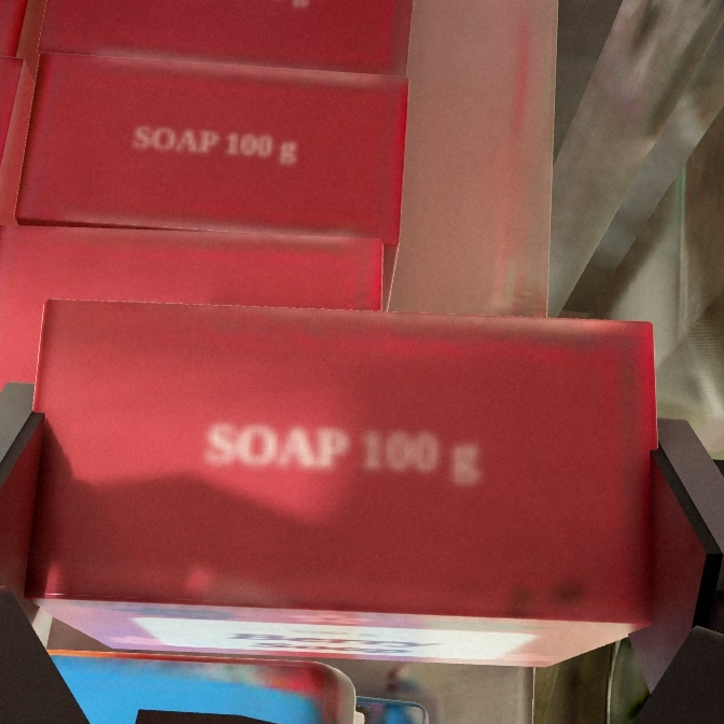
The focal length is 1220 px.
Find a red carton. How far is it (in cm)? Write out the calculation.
Location: (380, 513)
Endpoints: (37, 473), (650, 496)
Size in the image = sqrt((650 - 37)**2 + (496 - 473)**2) = 613 px
Actual size ~ 6.9 cm
Depth = focal length * actual size / size in the image = 1220 * 6.9 / 613 = 13.7 cm
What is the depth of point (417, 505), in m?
0.137
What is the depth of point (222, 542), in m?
0.136
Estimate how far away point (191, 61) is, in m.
0.235
